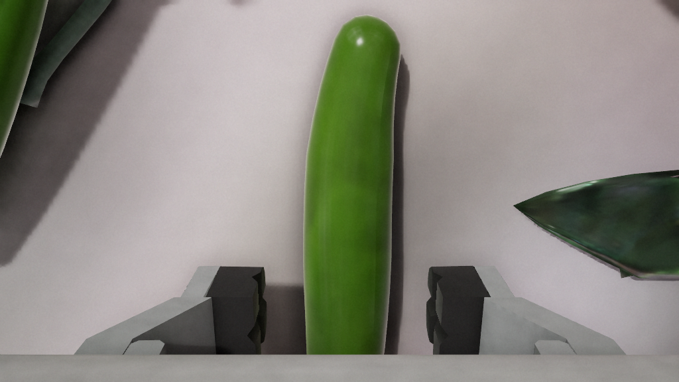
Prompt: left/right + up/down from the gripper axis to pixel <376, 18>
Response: right: 0.006 m, up: 0.062 m

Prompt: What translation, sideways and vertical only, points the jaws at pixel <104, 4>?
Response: left: 0.054 m, up: 0.065 m

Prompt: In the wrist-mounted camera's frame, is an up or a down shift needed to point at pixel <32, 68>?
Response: up

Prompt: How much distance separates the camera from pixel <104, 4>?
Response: roughly 0.119 m

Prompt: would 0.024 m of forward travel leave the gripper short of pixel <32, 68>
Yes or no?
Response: no

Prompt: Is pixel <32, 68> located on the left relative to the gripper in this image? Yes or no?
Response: yes

